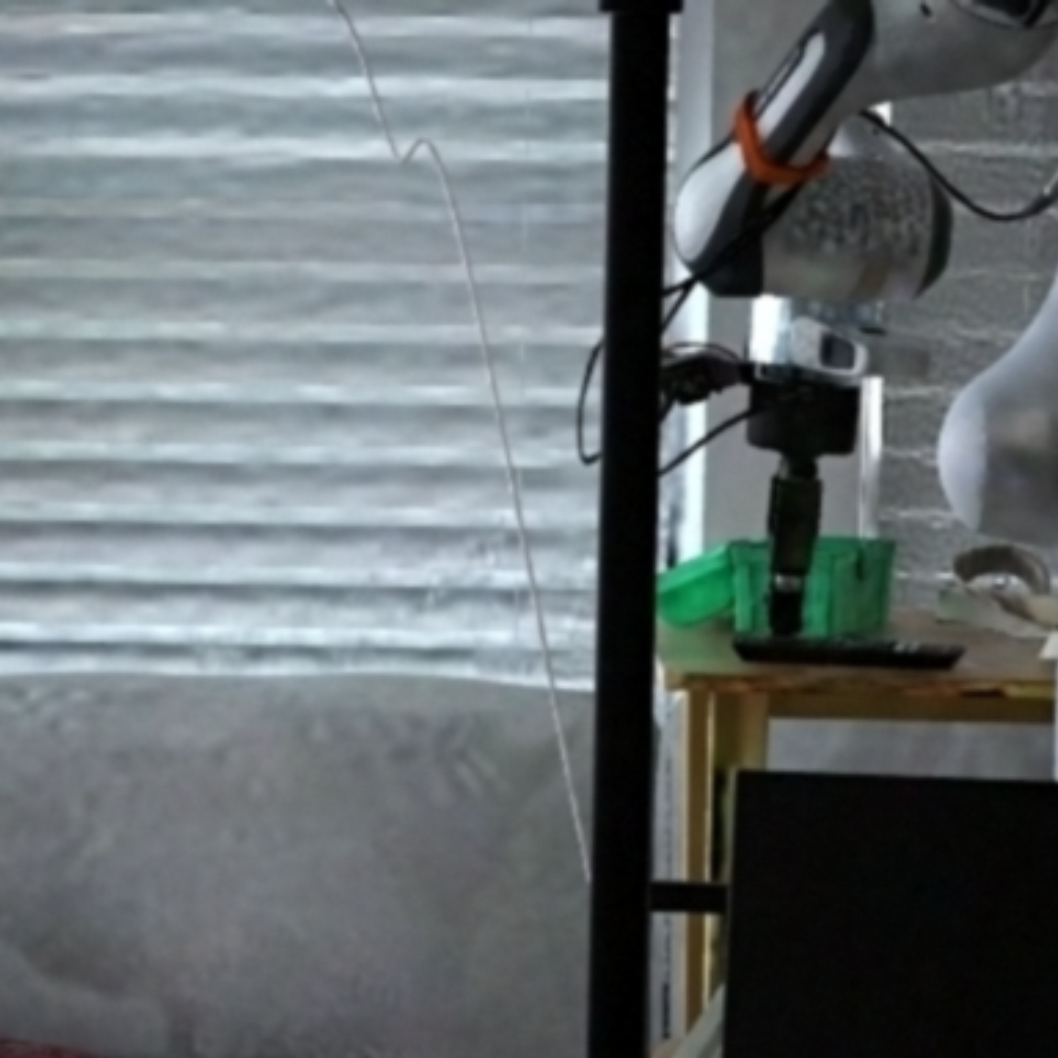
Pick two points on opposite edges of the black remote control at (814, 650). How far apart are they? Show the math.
True size ≈ 15.1 cm
Edge pixels: (733, 647), (961, 657)
Size in pixels = √((961 − 733)² + (657 − 647)²) = 228 px
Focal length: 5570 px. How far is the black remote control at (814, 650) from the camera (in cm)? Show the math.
Depth = focal length × true size / size in pixels = 5570 × 15.1 / 228 = 368.9 cm
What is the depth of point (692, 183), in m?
3.65
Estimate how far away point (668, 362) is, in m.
3.77
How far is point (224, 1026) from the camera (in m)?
5.00
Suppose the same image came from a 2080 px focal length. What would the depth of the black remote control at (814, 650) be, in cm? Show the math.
Depth = focal length × true size / size in pixels = 2080 × 15.1 / 228 = 137.8 cm
